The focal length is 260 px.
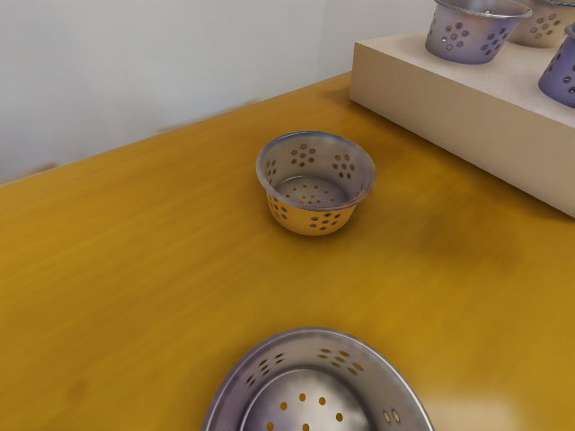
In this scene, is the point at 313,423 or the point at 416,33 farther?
the point at 416,33

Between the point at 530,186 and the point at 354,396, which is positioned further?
the point at 530,186

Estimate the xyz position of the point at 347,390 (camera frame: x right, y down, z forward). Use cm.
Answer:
(2.7, 7.9, 11.6)

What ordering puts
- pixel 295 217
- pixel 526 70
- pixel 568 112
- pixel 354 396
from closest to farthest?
pixel 354 396
pixel 295 217
pixel 568 112
pixel 526 70

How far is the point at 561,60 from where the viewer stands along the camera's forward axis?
176 mm

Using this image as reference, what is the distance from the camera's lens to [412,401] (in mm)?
85

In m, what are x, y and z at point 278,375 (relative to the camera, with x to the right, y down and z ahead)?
(-0.004, 0.074, 0.118)

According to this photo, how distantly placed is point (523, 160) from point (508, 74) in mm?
77

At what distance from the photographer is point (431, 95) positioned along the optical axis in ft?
0.718

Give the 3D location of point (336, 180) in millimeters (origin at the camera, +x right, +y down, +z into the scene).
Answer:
(38, -27, 198)

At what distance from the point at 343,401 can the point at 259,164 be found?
128 millimetres

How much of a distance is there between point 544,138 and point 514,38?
0.157 meters

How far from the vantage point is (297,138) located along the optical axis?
7.12 inches

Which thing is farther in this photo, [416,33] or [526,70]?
[416,33]

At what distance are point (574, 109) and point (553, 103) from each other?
12 millimetres

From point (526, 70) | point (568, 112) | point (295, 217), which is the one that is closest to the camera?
point (295, 217)

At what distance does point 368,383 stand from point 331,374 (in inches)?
0.82

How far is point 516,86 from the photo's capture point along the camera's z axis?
19.8cm

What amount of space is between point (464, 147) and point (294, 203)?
179mm

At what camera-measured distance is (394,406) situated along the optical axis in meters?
0.093

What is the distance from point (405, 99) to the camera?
9.39 inches

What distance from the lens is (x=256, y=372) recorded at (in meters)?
0.101

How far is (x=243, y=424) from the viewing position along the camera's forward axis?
0.351 feet
